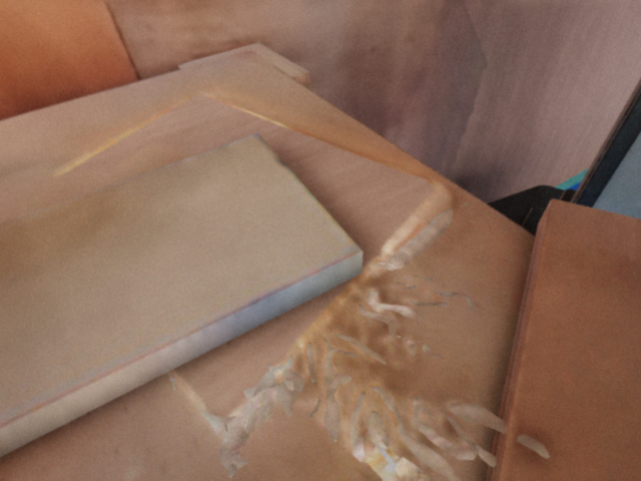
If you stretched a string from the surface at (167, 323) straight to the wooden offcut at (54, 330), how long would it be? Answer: Straight line: 4.7 cm.
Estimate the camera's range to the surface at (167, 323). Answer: Roughly 14.0 cm from the viewpoint.
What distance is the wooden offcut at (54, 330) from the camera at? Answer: That's 14.1 cm.
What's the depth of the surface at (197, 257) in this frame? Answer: 16.4 cm, roughly.
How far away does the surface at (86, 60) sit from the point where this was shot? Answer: It's 35.2 cm away.
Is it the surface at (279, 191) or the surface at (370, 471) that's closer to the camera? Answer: The surface at (370, 471), it seems.
